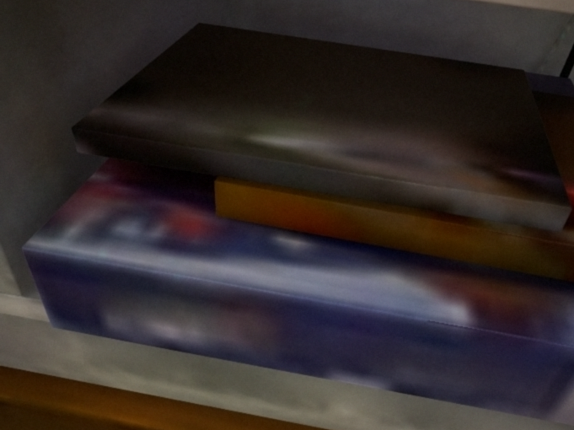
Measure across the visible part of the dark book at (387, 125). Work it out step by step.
Real size ≈ 19.4 cm
Endpoints: (125, 82), (552, 152)
Size in pixels = √((552 - 125)² + (152 - 82)²) = 433 px
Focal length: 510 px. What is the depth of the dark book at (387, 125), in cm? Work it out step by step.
Depth = focal length · real size / size in pixels = 510 · 19.4 / 433 = 22.8 cm
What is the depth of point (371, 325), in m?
0.186
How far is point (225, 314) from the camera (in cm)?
19.5
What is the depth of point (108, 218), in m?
0.207
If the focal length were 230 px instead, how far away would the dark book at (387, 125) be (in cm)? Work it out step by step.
Depth = focal length · real size / size in pixels = 230 · 19.4 / 433 = 10.3 cm
